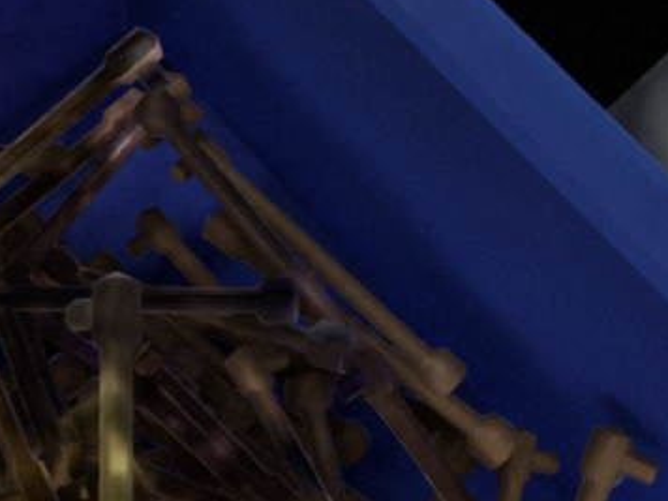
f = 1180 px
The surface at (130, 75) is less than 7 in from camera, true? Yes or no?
no

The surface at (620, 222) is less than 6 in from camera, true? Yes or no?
no

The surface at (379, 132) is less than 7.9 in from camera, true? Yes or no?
no

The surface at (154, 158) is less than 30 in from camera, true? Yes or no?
yes

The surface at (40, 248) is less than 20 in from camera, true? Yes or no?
yes

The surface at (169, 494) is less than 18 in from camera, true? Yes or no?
yes

